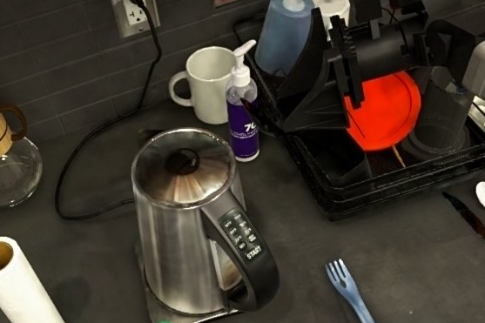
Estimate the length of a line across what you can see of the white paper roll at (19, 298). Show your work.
Actual span ≈ 5.0 cm
Edges: (3, 310), (40, 283)
Apparent span = √((40 − 3)² + (310 − 283)²) = 46 px
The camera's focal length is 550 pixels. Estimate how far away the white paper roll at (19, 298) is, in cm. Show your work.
Depth = focal length × actual span ÷ apparent span = 550 × 5.0 ÷ 46 = 59.8 cm
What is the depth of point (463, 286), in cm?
73.8
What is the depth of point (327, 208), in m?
0.780
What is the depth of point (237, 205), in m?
0.581
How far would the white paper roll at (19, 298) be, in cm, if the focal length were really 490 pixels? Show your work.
Depth = focal length × actual span ÷ apparent span = 490 × 5.0 ÷ 46 = 53.3 cm
